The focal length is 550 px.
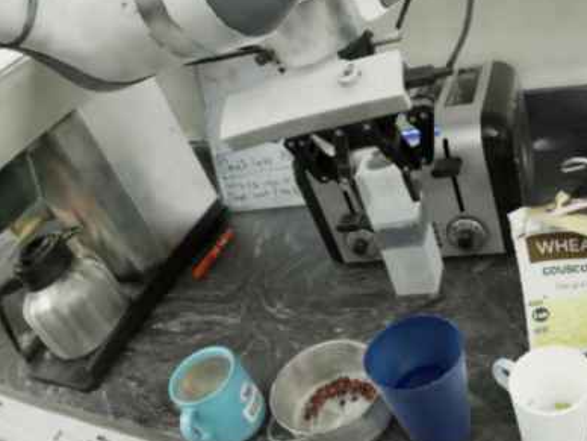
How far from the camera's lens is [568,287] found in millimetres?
448

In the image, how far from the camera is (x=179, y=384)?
579mm

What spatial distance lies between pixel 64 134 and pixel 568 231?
2.300 feet

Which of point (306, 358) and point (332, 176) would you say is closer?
point (332, 176)

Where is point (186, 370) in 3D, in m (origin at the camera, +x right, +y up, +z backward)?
(-0.121, -0.165, -0.592)

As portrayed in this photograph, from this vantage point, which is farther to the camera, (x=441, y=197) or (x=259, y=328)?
(x=259, y=328)

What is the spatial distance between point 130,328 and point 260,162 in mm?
372

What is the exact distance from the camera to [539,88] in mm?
785

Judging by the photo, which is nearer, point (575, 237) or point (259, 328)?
point (575, 237)

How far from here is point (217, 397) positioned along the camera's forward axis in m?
0.53

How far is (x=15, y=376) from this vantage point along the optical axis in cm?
89.5

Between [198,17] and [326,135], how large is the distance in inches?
8.54

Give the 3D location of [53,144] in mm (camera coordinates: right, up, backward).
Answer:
(-374, 124, -804)

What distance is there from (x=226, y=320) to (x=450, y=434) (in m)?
0.41

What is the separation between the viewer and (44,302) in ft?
2.59

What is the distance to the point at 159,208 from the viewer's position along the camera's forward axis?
914 millimetres

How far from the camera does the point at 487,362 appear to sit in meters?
0.53
